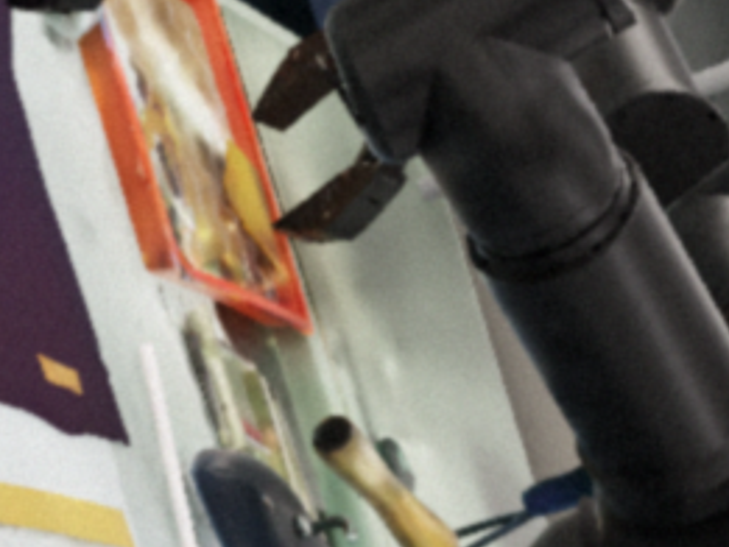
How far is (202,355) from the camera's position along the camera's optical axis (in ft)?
12.268

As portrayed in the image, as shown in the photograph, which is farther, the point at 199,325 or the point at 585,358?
the point at 199,325

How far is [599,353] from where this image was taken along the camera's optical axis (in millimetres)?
2749

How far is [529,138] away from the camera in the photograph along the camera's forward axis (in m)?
2.685

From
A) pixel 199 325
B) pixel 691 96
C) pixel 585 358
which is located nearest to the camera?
pixel 585 358

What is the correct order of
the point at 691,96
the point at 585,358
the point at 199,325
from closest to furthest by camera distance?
the point at 585,358 → the point at 691,96 → the point at 199,325

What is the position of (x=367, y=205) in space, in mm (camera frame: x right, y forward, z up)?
(2, 3843, 42)

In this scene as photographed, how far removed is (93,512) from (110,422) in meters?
0.111

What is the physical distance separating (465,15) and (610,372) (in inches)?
7.21

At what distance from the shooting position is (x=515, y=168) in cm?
268.8

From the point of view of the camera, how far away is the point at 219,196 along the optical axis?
12.730ft

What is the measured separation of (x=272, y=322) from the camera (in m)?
3.922

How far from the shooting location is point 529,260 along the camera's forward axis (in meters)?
2.718

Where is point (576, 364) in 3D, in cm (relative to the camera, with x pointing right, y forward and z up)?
(9.4, 275.7, -4.0)

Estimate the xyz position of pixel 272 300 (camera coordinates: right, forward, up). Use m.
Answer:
(-0.058, 3.923, -0.017)

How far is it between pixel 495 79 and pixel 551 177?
0.049 meters

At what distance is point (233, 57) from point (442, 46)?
131.5 centimetres

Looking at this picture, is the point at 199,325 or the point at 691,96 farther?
the point at 199,325

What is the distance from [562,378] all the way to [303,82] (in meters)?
1.160

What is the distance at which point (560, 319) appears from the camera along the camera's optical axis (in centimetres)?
273.6

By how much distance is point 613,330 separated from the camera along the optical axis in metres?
2.741

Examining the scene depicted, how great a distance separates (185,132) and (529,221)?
1171mm
